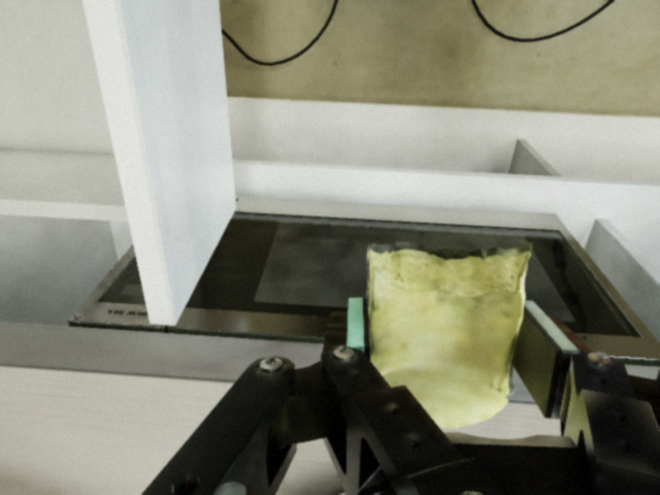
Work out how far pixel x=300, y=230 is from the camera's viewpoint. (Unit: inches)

22.3 inches

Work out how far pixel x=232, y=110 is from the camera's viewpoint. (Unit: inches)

38.6 inches

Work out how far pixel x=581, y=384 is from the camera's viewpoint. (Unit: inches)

4.3 inches

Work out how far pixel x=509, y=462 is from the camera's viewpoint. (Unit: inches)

3.4 inches

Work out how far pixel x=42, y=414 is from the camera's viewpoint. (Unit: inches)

11.4 inches

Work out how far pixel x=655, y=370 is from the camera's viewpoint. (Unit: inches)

11.3 inches

